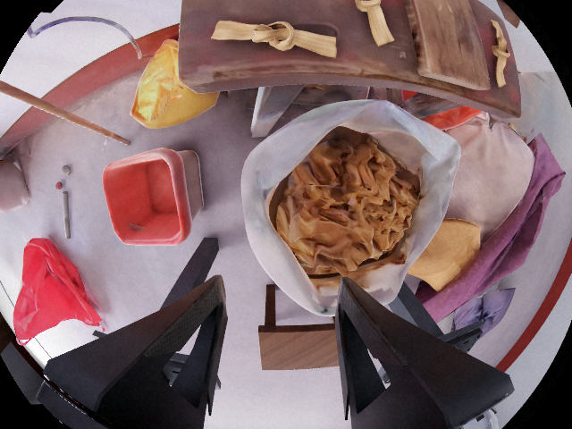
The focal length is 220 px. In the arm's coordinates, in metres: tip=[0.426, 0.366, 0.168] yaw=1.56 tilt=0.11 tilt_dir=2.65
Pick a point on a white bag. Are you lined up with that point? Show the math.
White bag: at (354, 181)
Where the gripper would land: (277, 184)
Error right in the picture ≈ 0.113 m
Error up in the picture ≈ 0.006 m
Picture right, in the arm's axes = (cos(yaw), sin(yaw)) = (cos(1.56), sin(1.56)) = (0.011, 1.000)
Picture up, in the arm's axes = (-sin(yaw), cos(yaw)) = (-1.000, 0.011)
Move = error right · picture right + error up · picture up = 0.113 · (0.011, 1.000) + 0.006 · (-1.000, 0.011) = (-0.005, 0.113) m
Target = tip + move = (0.426, 0.366) + (-0.005, 0.113) = (0.421, 0.479) m
Length of the move = √((-0.005)² + 0.113²) = 0.113 m
Lined up (within 0.02 m)? 0.113 ≥ 0.02, so no
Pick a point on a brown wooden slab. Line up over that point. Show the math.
Brown wooden slab: at (441, 36)
Where the gripper would land: (277, 184)
Error right in the picture ≈ 0.123 m
Error up in the picture ≈ 0.160 m
Picture right, in the arm's axes = (cos(yaw), sin(yaw)) = (cos(1.56), sin(1.56)) = (0.011, 1.000)
Picture up, in the arm's axes = (-sin(yaw), cos(yaw)) = (-1.000, 0.011)
Move = error right · picture right + error up · picture up = 0.123 · (0.011, 1.000) + 0.160 · (-1.000, 0.011) = (-0.159, 0.125) m
Target = tip + move = (0.426, 0.366) + (-0.159, 0.125) = (0.267, 0.491) m
Length of the move = √((-0.159)² + 0.125²) = 0.202 m
Already lined up (within 0.02 m)? 0.202 ≥ 0.02, so no
